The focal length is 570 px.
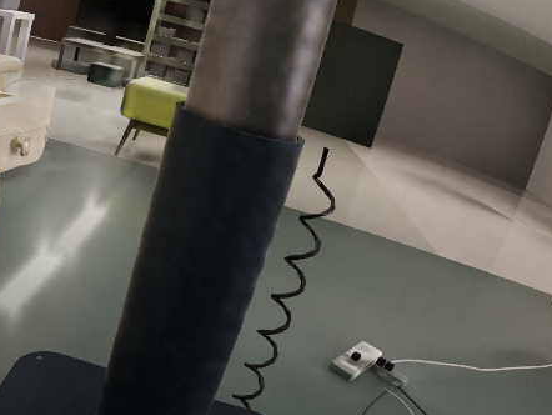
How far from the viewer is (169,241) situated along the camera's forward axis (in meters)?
0.618

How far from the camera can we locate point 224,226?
1.987 feet

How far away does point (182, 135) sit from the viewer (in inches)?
23.58

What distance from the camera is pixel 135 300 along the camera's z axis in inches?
25.87

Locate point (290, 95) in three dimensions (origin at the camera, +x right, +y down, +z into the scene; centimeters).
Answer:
(1.7, -11.6, 59.1)

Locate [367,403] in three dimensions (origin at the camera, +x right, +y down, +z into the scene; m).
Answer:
(0.304, 0.598, 1.705)

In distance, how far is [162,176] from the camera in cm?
62.6

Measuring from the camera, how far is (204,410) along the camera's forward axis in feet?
2.345

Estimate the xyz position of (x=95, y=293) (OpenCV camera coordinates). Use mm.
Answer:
(-584, 279, 1774)

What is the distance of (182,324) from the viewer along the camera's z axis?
0.636 meters

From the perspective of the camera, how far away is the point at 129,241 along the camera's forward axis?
2254mm

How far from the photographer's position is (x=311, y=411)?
5.128 feet
